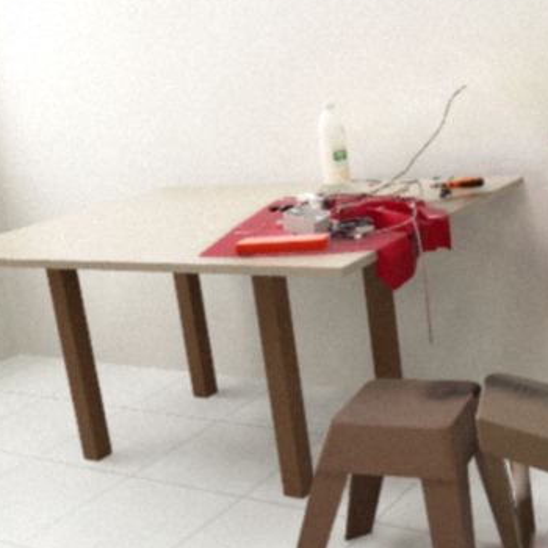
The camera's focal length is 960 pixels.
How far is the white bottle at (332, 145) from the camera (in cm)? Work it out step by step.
Actual size ≈ 26.3 cm
Opposite edges: (328, 108), (338, 189)
Apparent size = sqrt((338 - 328)^2 + (189 - 108)^2) = 82 px
Depth = focal length * actual size / apparent size = 960 * 26.3 / 82 = 307.9 cm
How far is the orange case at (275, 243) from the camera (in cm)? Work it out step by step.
Actual size ≈ 23.8 cm
Opposite edges: (234, 246), (331, 241)
Apparent size = sqrt((331 - 234)^2 + (246 - 241)^2) = 97 px
Depth = focal length * actual size / apparent size = 960 * 23.8 / 97 = 235.5 cm
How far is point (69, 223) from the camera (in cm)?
317.0
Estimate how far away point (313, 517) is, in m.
2.118
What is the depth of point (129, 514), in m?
2.786
